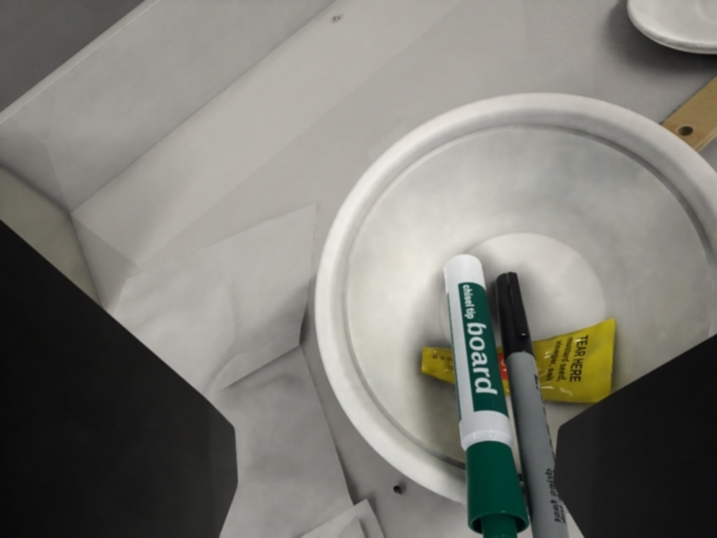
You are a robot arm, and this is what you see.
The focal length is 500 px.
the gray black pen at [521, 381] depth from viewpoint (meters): 0.182
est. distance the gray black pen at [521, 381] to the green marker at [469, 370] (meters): 0.019
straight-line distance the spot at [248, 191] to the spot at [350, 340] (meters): 0.249
